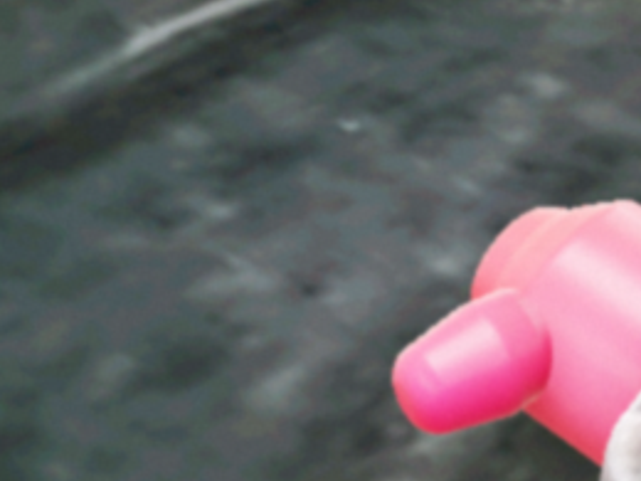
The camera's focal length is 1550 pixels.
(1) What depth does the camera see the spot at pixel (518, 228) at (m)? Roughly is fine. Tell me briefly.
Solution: Maybe 0.19 m.
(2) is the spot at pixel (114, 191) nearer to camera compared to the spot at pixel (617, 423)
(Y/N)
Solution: N
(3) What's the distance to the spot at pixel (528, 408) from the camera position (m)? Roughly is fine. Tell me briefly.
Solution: Approximately 0.18 m.
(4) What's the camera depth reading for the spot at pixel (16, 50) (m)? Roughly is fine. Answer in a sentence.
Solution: I'd say 0.26 m.
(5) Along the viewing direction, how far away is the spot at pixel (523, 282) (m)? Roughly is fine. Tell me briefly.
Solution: Looks like 0.18 m.
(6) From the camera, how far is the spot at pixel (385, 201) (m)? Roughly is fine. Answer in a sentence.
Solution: It's about 0.23 m away.
